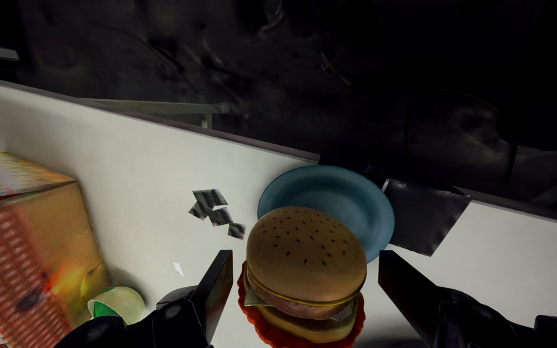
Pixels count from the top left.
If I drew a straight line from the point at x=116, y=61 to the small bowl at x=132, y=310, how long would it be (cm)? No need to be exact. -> Just about 139 centimetres.
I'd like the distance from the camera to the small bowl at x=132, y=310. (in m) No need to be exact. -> Depth: 0.25 metres.
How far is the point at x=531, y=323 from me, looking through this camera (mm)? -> Looks like 127 millimetres.
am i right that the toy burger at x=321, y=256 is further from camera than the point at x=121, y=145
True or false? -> false
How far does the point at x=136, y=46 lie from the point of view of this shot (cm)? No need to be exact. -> Somewhere near 96 centimetres.
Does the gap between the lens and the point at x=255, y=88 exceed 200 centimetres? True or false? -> false
